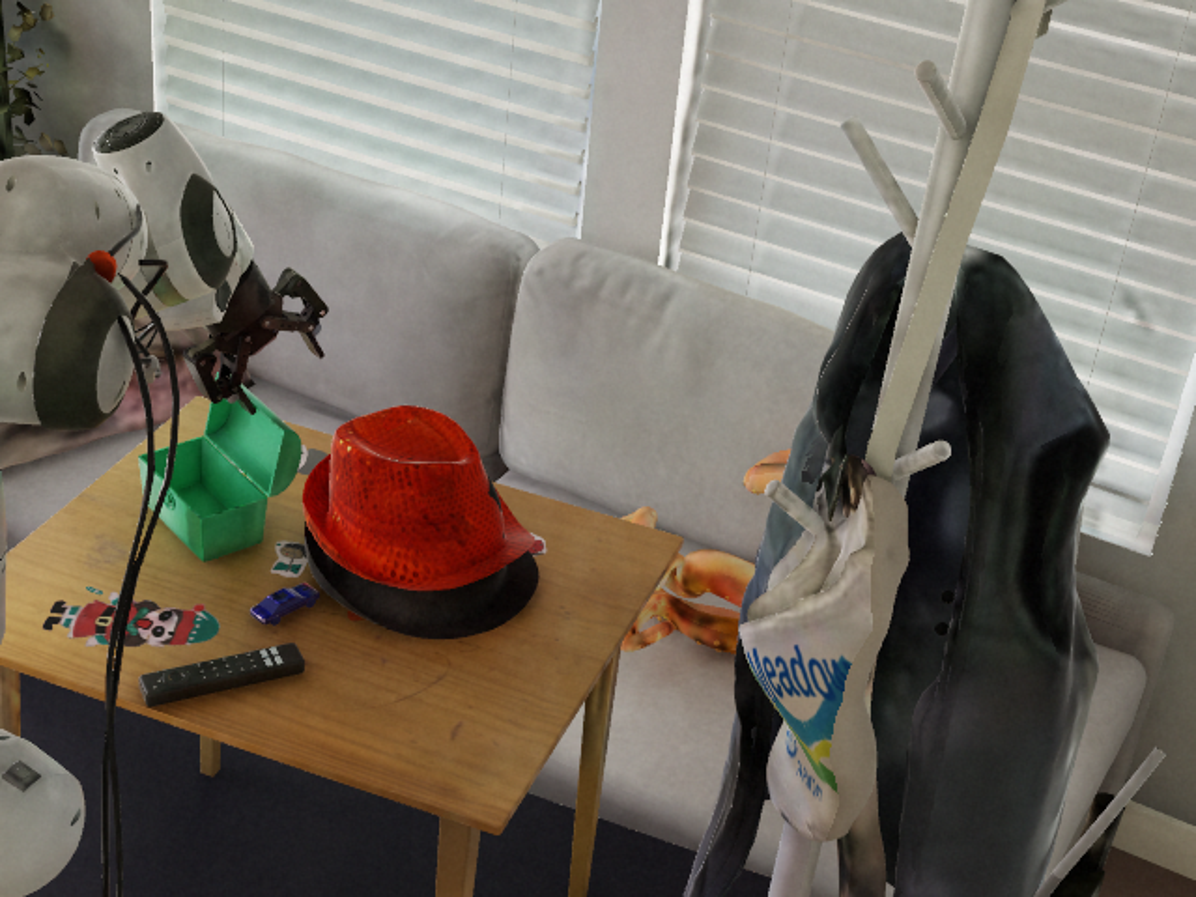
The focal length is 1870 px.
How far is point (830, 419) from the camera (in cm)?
160.9
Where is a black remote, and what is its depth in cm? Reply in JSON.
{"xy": [202, 675], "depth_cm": 170.6}
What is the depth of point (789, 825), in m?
1.79
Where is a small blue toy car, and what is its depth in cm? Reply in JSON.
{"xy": [294, 595], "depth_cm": 181.9}
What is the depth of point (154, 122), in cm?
166.7
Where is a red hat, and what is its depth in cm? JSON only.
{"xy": [357, 499], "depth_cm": 182.0}
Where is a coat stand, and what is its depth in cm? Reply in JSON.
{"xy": [922, 232], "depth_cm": 148.4}
